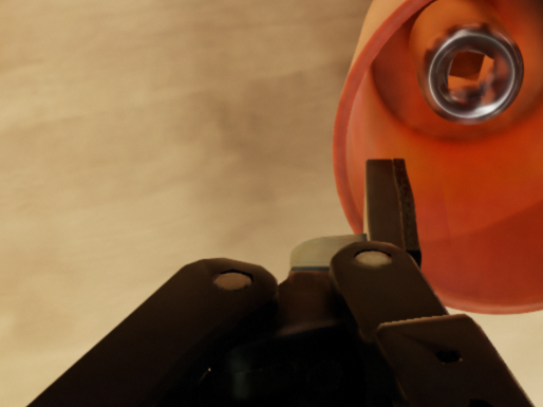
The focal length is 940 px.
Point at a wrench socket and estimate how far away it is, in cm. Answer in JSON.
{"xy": [473, 102], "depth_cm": 24.3}
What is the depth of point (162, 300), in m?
0.114
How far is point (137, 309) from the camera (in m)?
0.112
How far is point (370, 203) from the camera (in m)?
0.148
